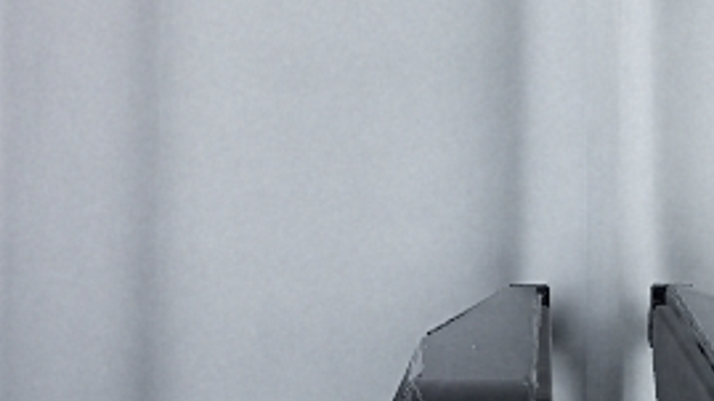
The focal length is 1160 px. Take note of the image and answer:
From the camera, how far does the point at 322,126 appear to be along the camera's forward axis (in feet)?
0.360

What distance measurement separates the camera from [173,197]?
0.111 m

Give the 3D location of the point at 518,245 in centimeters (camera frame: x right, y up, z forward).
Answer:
(1.5, -0.4, 10.5)

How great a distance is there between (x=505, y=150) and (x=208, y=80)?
0.094ft

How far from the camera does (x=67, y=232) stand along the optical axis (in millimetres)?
102

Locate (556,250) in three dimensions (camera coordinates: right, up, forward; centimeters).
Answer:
(1.6, -0.4, 9.5)

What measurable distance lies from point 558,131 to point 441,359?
0.030 meters

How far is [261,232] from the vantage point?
0.360 feet

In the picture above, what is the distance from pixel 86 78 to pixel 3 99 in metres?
0.010

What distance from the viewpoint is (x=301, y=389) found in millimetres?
108

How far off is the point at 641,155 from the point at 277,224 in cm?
3.5

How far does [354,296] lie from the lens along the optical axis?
4.26 inches

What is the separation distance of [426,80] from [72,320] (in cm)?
3.8

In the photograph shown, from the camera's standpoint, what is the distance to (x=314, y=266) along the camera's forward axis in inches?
4.28

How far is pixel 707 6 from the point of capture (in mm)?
105

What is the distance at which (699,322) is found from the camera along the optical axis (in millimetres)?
78

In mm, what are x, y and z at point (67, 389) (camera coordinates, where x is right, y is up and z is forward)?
(-24, -16, 101)
